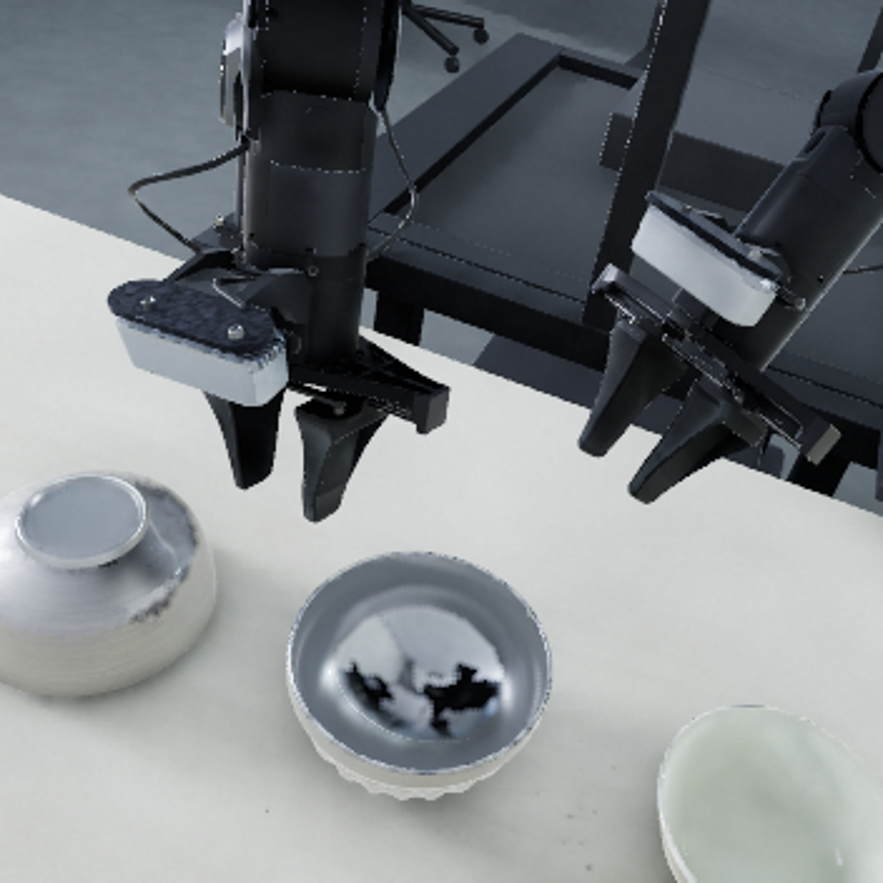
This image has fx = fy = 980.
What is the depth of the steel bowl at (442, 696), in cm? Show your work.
Physical size ≈ 13.6 cm
Opposite edges: (286, 676), (551, 676)
Size in pixels = 551 − 286 = 265 px
Distance from the camera = focal length × physical size / size in pixels = 980 × 13.6 / 265 = 50.3 cm
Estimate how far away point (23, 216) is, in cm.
86.9
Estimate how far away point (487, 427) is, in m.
0.760
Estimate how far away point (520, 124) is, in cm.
124.6
